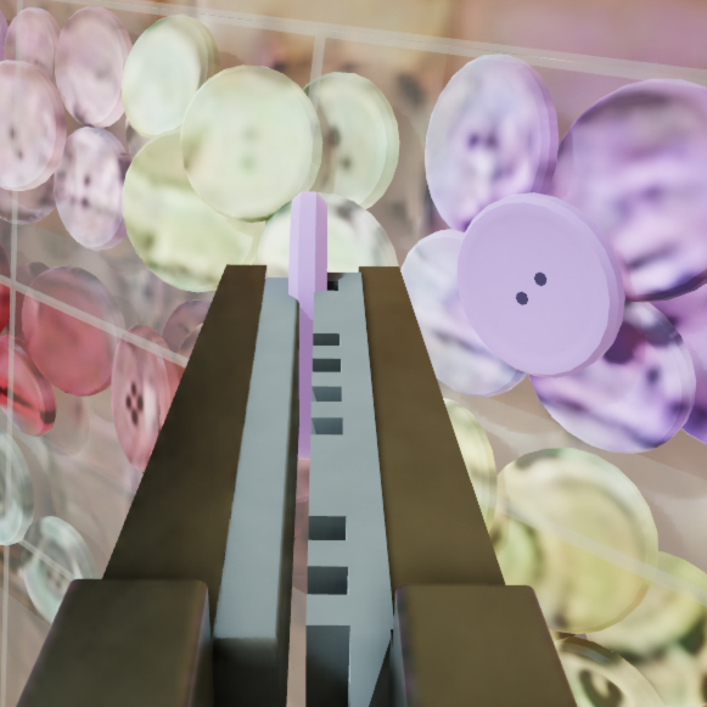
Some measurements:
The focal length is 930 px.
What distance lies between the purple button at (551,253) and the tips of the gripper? Something like 4.0 cm.
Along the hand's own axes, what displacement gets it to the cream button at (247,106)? The cream button at (247,106) is 1.1 cm to the left, 0.5 cm up and 6.8 cm forward.
